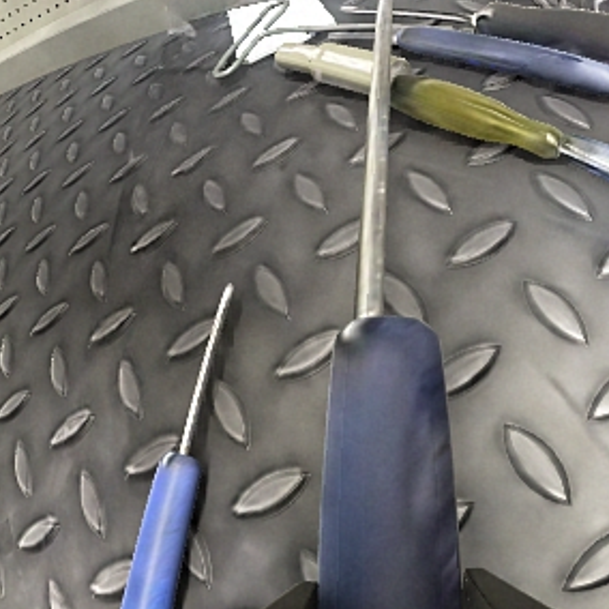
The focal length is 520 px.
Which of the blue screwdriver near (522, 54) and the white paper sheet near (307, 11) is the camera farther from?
white paper sheet
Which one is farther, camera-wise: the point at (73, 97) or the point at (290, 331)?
point at (73, 97)
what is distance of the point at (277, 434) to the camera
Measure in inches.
6.2
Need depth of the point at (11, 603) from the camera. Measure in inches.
6.5
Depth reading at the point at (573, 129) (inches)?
6.7
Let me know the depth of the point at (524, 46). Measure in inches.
7.2
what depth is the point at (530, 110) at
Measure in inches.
7.2
